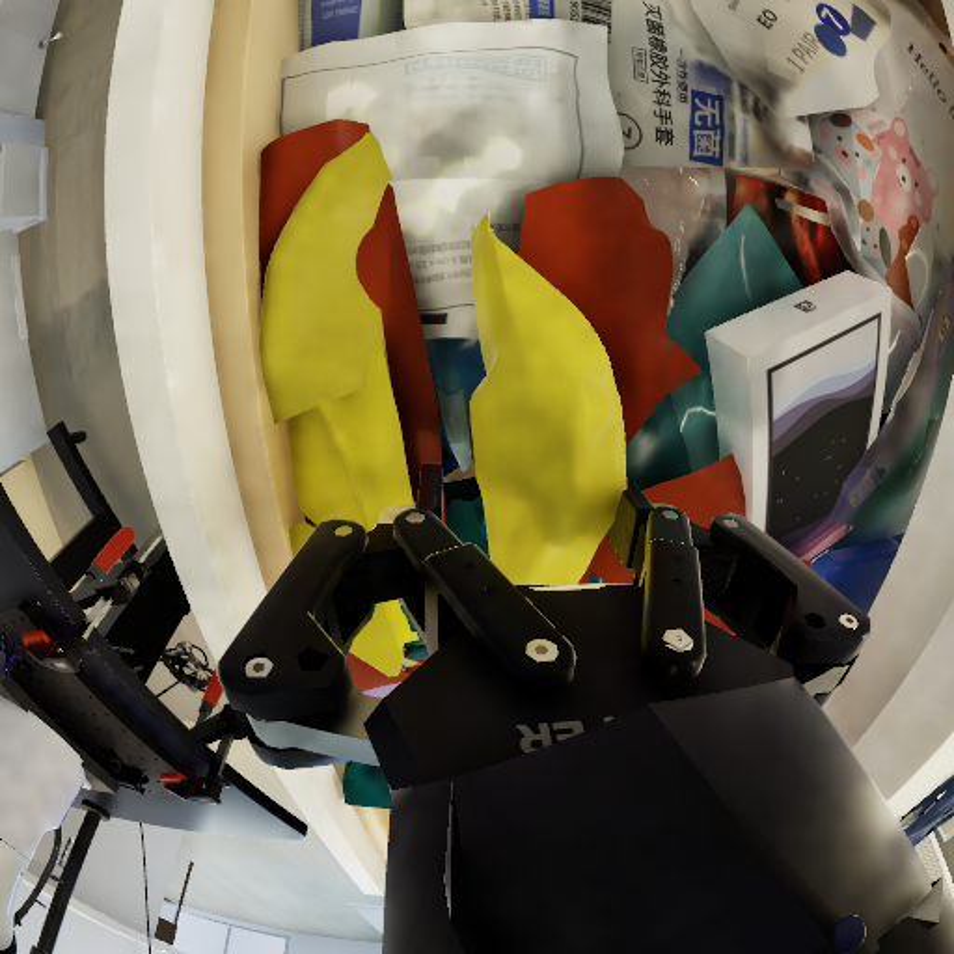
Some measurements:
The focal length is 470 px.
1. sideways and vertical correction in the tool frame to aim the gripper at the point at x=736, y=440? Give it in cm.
right: 9.9 cm; up: 1.2 cm
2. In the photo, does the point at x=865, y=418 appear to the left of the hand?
no
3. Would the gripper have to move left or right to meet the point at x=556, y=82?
right
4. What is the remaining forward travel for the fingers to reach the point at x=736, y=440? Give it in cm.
1.1 cm
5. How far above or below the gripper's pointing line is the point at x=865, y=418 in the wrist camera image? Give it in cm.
up: 2.7 cm
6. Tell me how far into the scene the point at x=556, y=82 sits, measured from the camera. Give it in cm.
12.5 cm
